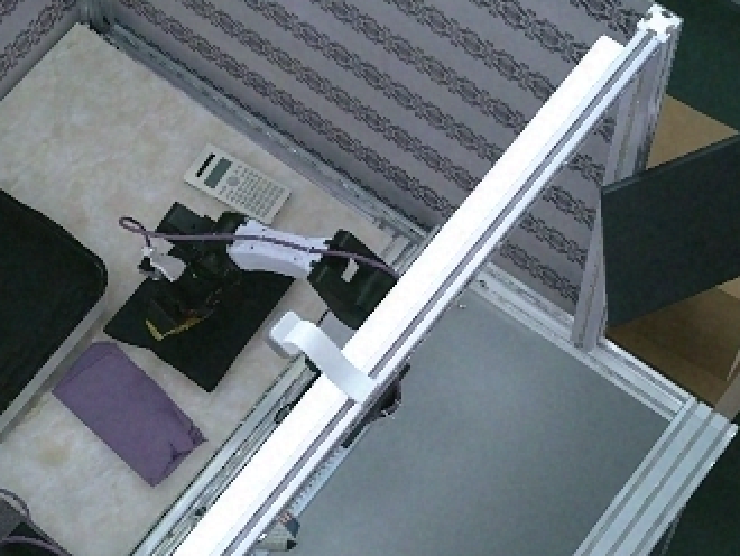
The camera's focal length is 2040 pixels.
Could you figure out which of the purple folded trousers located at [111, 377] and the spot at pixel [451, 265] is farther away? The purple folded trousers located at [111, 377].
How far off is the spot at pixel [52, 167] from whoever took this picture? 11.3 ft.
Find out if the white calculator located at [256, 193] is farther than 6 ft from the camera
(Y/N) Y.
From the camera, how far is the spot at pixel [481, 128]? 9.9 ft.
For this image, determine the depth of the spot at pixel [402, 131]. 10.5 ft.
